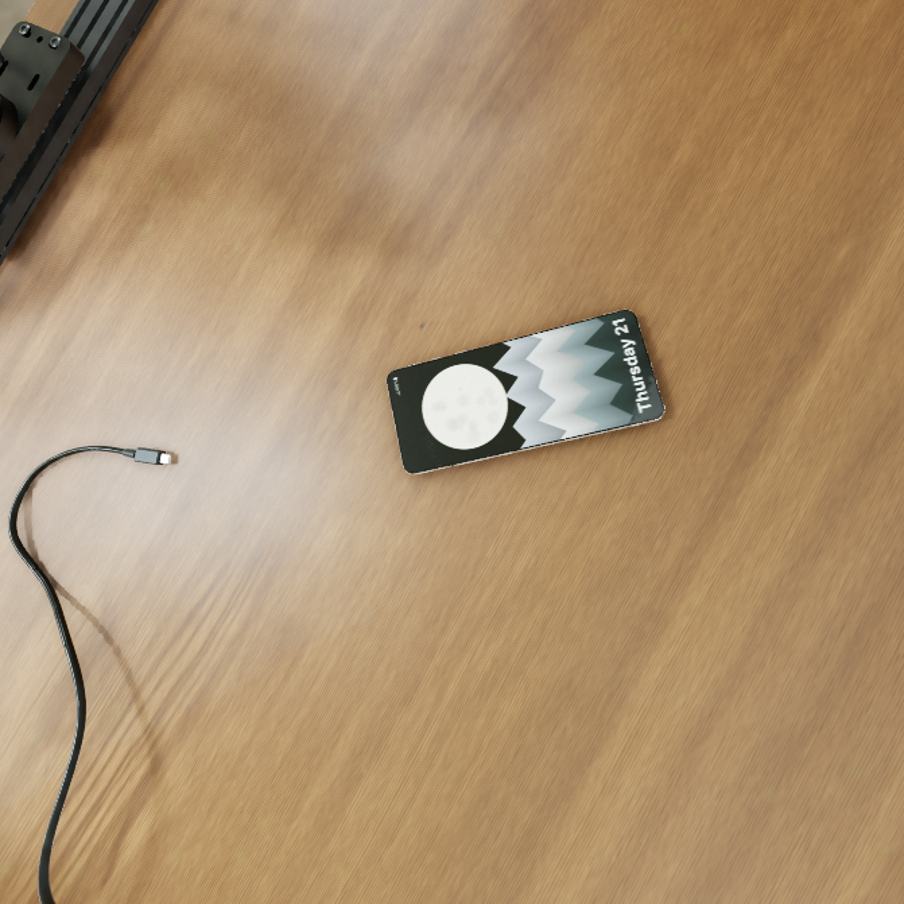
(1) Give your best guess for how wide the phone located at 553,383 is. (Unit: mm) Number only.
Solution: 70
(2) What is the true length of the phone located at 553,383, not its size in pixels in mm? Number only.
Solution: 164
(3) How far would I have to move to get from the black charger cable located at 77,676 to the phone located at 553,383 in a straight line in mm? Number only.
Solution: 368
